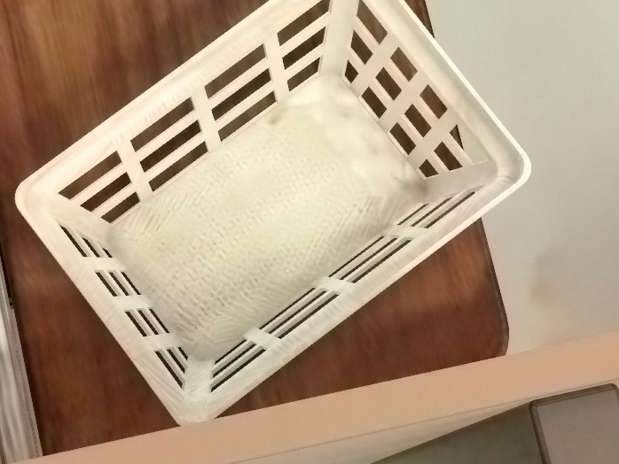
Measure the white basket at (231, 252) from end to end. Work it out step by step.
True span ≈ 14.7 cm
Edge pixels: (98, 315), (446, 54)
Span in pixels = √((446 − 98)² + (315 − 54)²) = 435 px
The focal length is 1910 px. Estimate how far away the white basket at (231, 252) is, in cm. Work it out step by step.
Depth = focal length × true span / span in pixels = 1910 × 14.7 / 435 = 64.5 cm
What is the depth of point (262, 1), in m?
0.710
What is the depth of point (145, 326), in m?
0.646
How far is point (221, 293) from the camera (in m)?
0.685
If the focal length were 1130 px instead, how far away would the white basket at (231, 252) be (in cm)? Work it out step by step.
Depth = focal length × true span / span in pixels = 1130 × 14.7 / 435 = 38.2 cm
